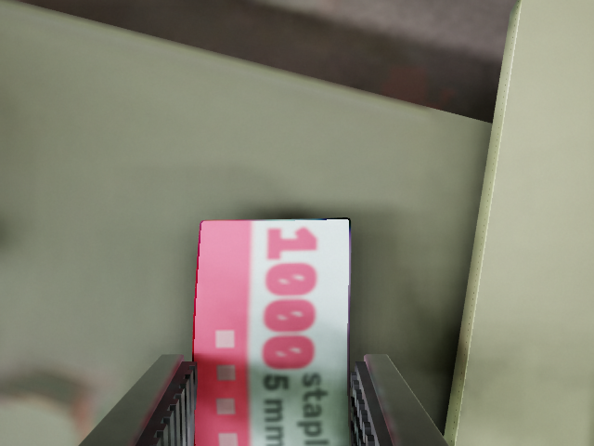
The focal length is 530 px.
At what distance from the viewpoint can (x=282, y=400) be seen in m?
0.11

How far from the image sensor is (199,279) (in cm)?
11.5

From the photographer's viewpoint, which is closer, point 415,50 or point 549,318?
point 549,318

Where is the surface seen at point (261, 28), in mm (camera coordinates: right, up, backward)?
(-70, 381, -1040)

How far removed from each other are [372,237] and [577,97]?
64 mm

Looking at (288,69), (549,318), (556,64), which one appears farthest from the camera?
(288,69)

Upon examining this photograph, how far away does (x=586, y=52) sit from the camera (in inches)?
5.51

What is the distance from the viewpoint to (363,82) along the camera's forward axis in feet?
3.29

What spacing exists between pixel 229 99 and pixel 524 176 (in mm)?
79

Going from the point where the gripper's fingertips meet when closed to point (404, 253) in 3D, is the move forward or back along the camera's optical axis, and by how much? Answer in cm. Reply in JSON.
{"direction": "forward", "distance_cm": 2.6}

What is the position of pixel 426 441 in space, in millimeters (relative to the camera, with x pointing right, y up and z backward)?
(18, -31, -75)

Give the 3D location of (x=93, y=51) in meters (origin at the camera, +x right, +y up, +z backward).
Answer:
(-0.058, 0.049, -0.151)

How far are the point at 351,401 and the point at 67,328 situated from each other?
2.77 inches

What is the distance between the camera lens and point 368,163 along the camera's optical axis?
0.462ft

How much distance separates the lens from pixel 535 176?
129 mm

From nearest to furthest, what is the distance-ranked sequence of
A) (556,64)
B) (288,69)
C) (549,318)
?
1. (549,318)
2. (556,64)
3. (288,69)

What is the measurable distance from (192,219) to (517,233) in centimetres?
7.9

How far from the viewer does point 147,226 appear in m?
0.14

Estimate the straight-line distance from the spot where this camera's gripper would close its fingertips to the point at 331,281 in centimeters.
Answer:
3.0

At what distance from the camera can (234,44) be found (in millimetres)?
1029

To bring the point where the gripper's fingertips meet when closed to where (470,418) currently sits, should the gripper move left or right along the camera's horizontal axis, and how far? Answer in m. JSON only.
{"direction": "right", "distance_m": 0.041}

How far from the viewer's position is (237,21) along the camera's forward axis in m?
1.04

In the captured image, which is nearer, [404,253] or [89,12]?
[404,253]

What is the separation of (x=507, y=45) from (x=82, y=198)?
12.3cm

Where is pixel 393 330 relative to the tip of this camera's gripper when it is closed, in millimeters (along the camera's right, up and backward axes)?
(28, 13, -20)

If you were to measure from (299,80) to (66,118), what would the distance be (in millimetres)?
65
